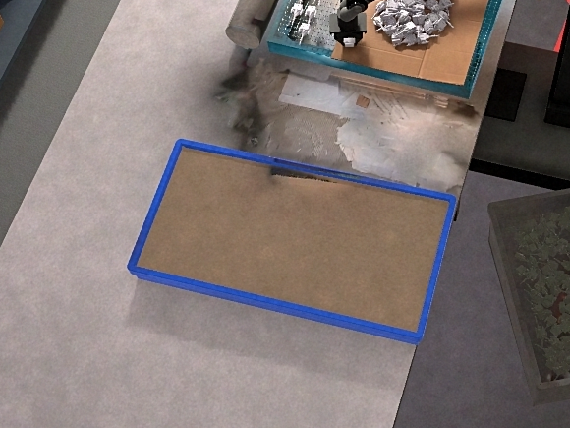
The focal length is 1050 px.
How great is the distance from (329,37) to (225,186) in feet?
1.93

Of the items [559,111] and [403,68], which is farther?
[559,111]

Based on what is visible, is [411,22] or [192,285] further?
[411,22]

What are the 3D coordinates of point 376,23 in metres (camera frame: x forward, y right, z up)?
(2.997, 0.263, 0.546)

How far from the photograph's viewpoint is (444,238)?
2673mm

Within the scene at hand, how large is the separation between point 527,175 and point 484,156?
160mm

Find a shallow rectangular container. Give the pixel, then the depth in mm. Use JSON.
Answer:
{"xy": [239, 226], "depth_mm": 2759}

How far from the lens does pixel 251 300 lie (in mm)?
2661

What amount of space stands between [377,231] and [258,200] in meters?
0.33

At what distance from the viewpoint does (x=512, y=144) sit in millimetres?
3484

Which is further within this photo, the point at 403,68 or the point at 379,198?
the point at 403,68

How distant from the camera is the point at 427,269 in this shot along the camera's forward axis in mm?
2653

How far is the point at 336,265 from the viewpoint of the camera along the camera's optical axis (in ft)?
8.80

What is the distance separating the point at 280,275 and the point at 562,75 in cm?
122.4

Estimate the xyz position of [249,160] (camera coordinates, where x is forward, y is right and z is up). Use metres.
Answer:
(2.846, -0.097, 0.144)

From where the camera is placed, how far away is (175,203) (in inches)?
110.60

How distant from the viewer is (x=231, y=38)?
3.07 meters

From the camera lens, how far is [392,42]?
296.9 cm
